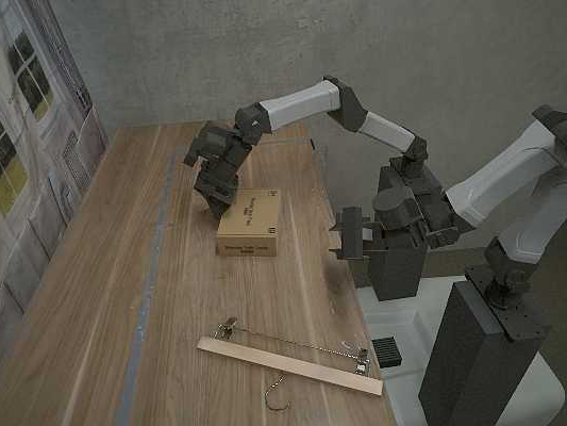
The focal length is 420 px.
closer to camera (the cardboard box at x=256, y=223 vs the wooden hanger at x=324, y=375) - the wooden hanger
the wooden hanger at x=324, y=375 to the cardboard box at x=256, y=223 dist - 402 mm
the spot at pixel x=404, y=82 vs the spot at pixel x=347, y=232 farther - the spot at pixel x=404, y=82
depth reading for the spot at pixel x=45, y=399 - 741 mm
estimated depth of the spot at pixel x=157, y=394 - 742 mm
measured distance the spot at pixel x=157, y=394 to the spot at pixel x=45, y=399 - 204 mm
further back: the spot at pixel x=173, y=91 or the spot at pixel x=19, y=35 - the spot at pixel x=173, y=91
